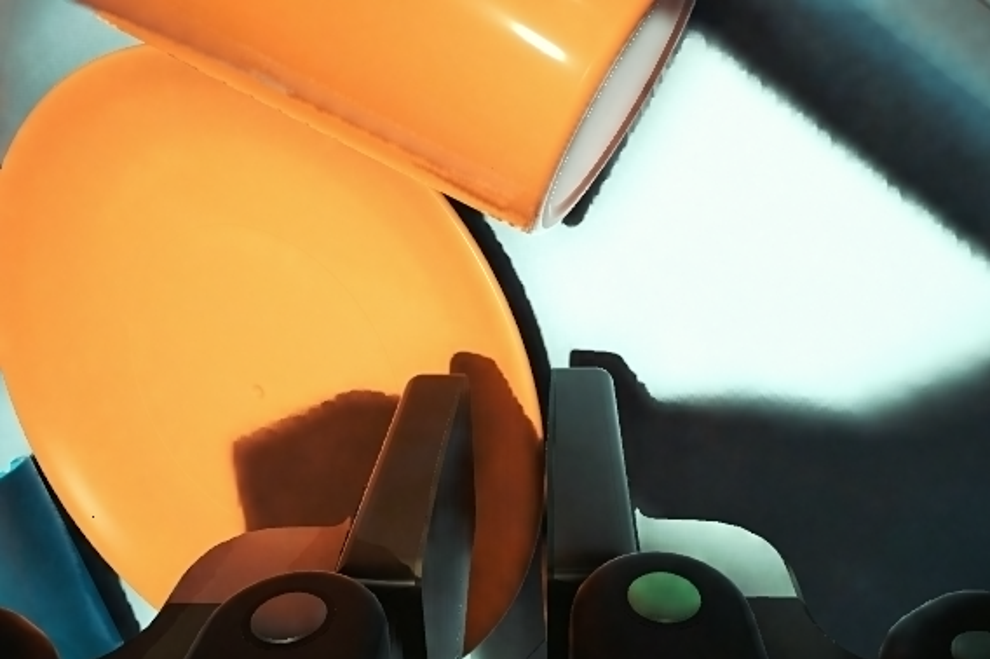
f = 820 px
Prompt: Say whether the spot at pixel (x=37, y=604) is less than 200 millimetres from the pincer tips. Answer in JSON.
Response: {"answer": true}

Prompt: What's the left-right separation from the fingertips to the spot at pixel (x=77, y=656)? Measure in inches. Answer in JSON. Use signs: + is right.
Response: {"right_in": -3.2}

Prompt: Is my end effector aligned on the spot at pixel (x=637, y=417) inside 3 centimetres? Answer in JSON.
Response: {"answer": true}

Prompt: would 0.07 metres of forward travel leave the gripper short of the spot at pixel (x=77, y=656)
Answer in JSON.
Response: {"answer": false}

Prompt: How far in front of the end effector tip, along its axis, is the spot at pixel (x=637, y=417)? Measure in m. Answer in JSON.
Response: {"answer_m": 0.007}

